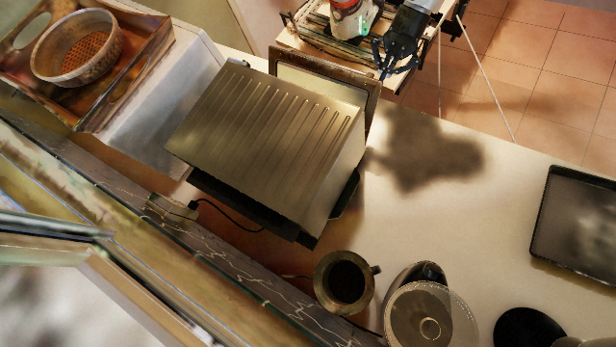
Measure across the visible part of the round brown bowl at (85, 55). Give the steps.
True size ≈ 25.2 cm
Opposite edges: (35, 75), (118, 25)
Apparent size = sqrt((118 - 35)^2 + (75 - 25)^2) = 97 px
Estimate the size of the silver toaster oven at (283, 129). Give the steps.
True size ≈ 48.0 cm
Opposite edges: (208, 85), (359, 175)
Apparent size = sqrt((359 - 208)^2 + (175 - 85)^2) = 176 px
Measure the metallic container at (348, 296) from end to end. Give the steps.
True size ≈ 12.7 cm
Opposite edges: (329, 311), (358, 254)
Apparent size = sqrt((358 - 329)^2 + (311 - 254)^2) = 64 px
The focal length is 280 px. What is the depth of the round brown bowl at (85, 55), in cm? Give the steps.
Distance from the camera = focal length * true size / apparent size = 280 * 25.2 / 97 = 72.7 cm
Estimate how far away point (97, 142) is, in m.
1.100
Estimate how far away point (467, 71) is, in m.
1.924
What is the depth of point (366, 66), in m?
1.155
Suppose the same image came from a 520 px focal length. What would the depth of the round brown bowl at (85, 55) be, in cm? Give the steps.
Distance from the camera = focal length * true size / apparent size = 520 * 25.2 / 97 = 135.1 cm
